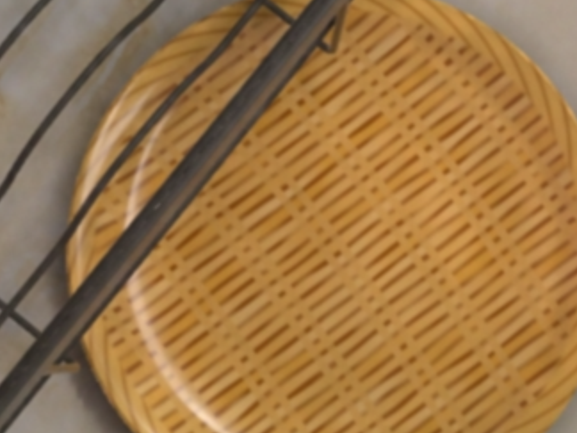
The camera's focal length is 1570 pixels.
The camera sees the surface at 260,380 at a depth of 520 millimetres.
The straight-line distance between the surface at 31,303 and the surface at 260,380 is 83 millimetres.
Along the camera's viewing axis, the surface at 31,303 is 532 millimetres out.
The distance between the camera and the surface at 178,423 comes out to 512 millimetres.
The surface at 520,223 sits 523 millimetres from the camera.
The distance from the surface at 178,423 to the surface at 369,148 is 111 millimetres.
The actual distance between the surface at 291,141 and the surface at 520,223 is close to 82 millimetres.
